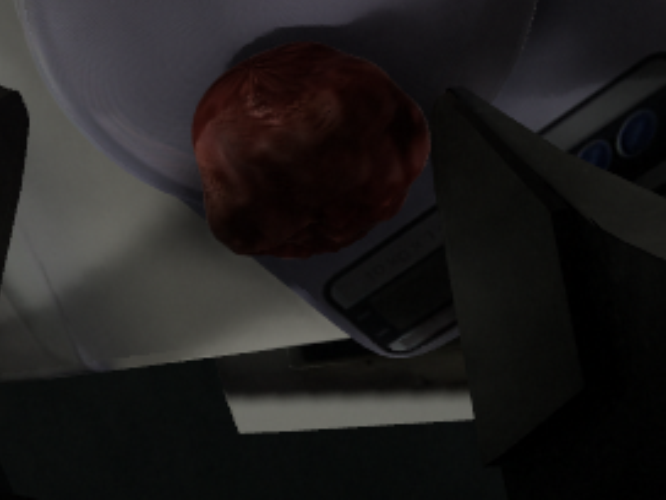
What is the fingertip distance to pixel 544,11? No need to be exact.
13 cm

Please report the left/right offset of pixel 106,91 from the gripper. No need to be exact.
left by 4 cm

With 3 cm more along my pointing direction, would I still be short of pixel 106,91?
yes

